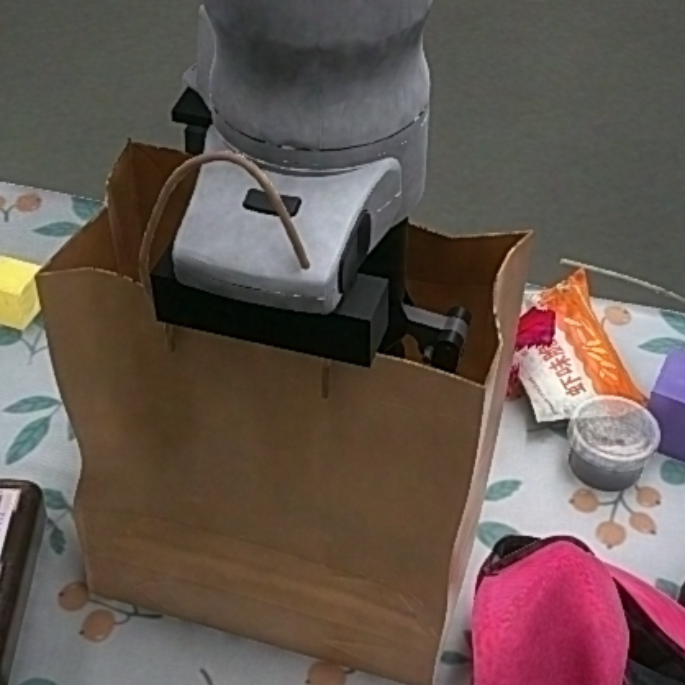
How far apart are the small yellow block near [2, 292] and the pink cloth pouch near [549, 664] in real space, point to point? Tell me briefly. roughly 46.4cm
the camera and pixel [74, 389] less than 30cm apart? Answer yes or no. no
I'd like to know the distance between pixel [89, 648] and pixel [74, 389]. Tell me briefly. Straight line: 18.0cm.
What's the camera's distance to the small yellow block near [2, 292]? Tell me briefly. That's 84.6cm.
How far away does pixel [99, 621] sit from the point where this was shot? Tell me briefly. Depth: 69.1cm.
